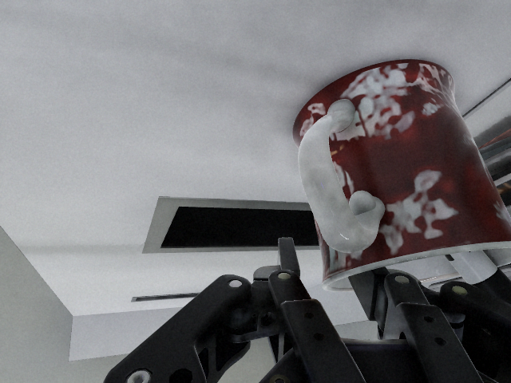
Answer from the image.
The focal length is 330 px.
**Question:** Calculate the end-effector-frame translation, excluding approach, that aligns the gripper with point 288,135.
**Answer:** Left: 1.4 cm, then up: 5.7 cm

**Question:** Which way, up or down in the wrist camera picture, should the jaws move so they point straight at point 157,171?
**Answer:** Up

**Question:** Tell me how far the end effector's fingertips are from point 189,109.
**Answer:** ~10.1 cm

**Question:** Tell me how much farther the gripper must advance to line up with point 157,171.
**Answer:** ~6.2 cm

**Question:** Could you work out how far sideways the hand has to go to line up with point 157,171?
**Answer:** Left: 10.1 cm

**Question:** Along the approach direction, how far is point 288,135 past the fingertips?
**Answer:** ~4.9 cm

